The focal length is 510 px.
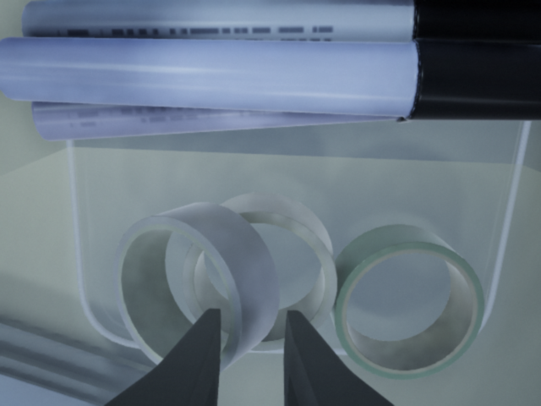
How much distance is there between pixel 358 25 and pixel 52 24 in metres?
0.072

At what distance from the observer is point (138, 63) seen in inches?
4.34

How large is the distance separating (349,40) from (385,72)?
0.015m

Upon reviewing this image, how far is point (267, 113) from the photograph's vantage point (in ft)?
0.419

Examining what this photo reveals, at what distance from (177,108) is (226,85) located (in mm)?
21

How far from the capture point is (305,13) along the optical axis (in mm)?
117

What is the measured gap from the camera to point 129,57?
0.363ft

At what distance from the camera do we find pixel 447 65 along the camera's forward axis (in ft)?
0.353

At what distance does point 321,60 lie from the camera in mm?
109

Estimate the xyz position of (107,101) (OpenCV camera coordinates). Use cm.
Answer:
(-3.7, -2.3, 11.6)

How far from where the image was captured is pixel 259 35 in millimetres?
118

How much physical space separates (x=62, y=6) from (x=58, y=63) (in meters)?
0.020

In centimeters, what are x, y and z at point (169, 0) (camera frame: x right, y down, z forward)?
(-2.4, -4.8, 12.1)

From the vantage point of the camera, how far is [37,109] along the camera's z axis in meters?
0.126

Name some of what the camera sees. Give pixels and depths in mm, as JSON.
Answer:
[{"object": "lavender marker", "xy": [63, 67], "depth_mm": 111}]
